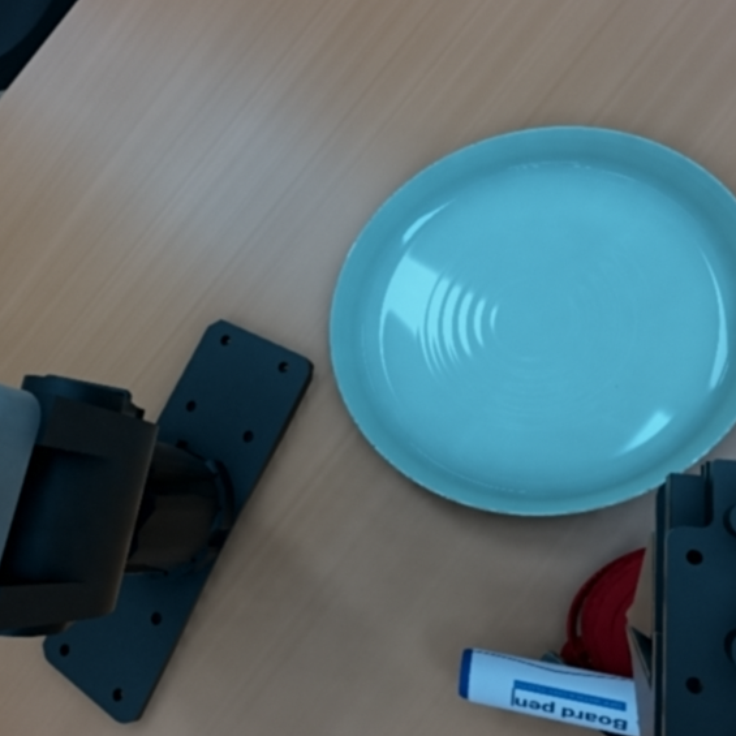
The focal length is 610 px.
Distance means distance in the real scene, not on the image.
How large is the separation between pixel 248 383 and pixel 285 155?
141mm

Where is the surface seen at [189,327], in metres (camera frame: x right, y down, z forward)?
(-0.102, -0.023, 0.349)

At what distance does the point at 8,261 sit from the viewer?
41.0 centimetres

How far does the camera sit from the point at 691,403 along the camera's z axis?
0.254 m

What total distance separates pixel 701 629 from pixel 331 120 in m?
0.328

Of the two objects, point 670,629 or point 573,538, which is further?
point 573,538

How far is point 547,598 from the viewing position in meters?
0.256

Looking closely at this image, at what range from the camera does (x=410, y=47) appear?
1.164 feet

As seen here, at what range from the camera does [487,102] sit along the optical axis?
329mm

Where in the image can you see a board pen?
(598, 698)

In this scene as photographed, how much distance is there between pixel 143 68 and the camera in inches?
16.53

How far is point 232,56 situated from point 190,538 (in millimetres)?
304

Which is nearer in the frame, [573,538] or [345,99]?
[573,538]

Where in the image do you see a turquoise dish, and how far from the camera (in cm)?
(495, 371), 28.3 cm

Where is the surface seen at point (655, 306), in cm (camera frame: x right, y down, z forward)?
(12.6, -2.7, 26.9)

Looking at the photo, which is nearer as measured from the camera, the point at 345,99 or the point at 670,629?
the point at 670,629

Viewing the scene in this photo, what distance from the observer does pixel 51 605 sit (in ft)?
0.591

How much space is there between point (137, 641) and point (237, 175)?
26.4 centimetres

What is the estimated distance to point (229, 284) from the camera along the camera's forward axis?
349 mm
